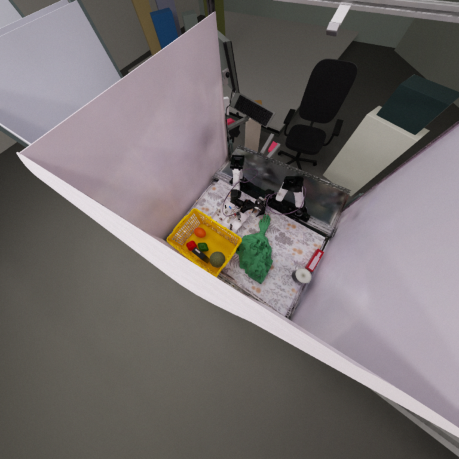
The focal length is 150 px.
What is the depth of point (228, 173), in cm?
156.8
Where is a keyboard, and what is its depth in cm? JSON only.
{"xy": [253, 113], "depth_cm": 128.6}
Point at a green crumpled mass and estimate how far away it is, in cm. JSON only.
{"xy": [251, 248], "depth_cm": 116.0}
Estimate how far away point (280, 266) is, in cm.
119.3
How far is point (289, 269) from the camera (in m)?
1.182
